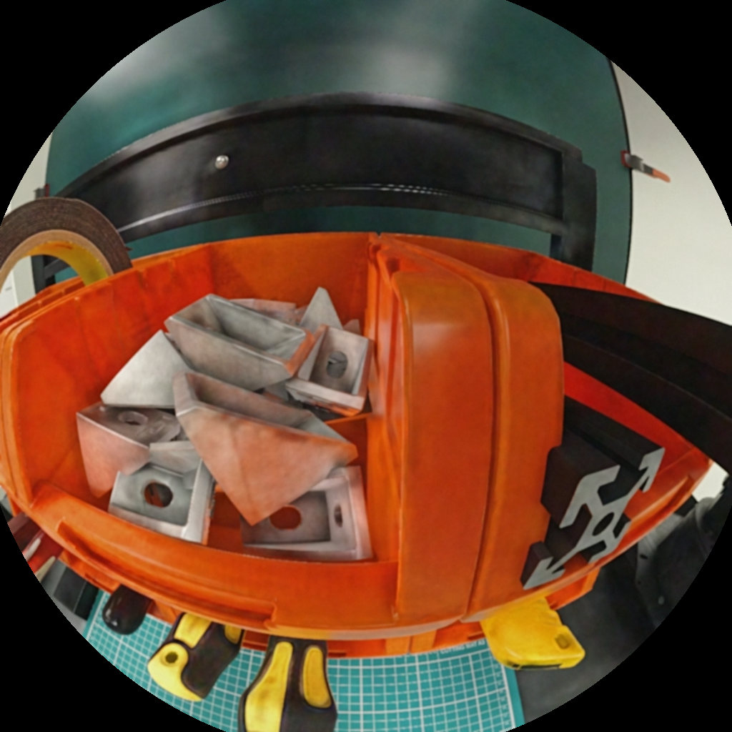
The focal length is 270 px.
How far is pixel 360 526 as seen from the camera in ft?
0.152

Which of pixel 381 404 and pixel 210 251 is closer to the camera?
pixel 381 404

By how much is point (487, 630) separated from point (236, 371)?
0.451 ft

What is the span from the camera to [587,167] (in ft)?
0.381

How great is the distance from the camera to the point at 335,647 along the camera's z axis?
0.070m

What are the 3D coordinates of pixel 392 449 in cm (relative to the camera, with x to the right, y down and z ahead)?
(0.6, 1.8, 5.7)

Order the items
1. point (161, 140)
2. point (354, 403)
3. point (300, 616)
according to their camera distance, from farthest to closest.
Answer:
point (161, 140) > point (354, 403) > point (300, 616)

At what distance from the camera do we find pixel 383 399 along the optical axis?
0.069 metres

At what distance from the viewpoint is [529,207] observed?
141 millimetres

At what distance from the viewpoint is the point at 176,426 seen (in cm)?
6.0

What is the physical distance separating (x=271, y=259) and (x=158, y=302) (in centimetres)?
7.0

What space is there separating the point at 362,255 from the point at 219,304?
0.307ft

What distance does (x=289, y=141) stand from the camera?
12.0 centimetres

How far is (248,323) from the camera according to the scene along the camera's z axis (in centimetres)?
7.4

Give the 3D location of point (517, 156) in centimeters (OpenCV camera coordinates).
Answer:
(10.4, -14.4, 12.5)

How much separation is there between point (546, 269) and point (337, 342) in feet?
0.440

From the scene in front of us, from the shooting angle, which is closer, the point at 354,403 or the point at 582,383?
the point at 354,403
